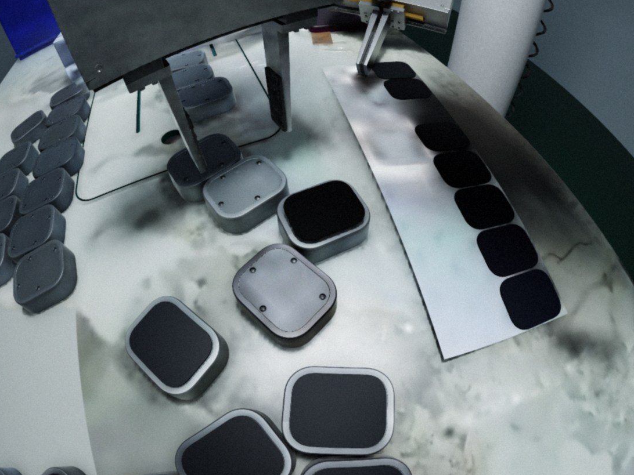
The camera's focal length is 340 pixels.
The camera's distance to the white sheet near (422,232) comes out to 9.8 inches.
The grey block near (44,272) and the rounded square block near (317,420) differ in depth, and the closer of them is the rounded square block.
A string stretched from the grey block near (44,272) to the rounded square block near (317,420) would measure 9.3 inches.
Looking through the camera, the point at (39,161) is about 11.3 inches away.
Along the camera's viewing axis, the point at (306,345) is 8.2 inches out.
